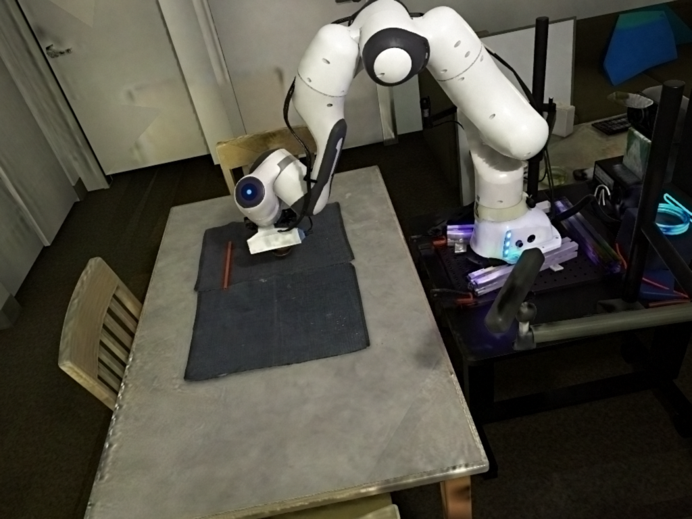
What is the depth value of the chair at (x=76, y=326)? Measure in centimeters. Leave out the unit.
127
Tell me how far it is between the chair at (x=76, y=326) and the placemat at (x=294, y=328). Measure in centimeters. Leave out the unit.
51
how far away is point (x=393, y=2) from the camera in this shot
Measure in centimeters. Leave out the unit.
103
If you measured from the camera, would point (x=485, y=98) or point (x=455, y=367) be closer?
point (x=485, y=98)
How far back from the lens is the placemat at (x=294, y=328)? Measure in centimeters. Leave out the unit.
131
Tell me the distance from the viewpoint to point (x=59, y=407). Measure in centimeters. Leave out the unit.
227
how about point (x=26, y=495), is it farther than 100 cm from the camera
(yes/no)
Yes
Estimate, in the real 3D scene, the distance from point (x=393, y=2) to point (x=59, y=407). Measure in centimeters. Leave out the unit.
212
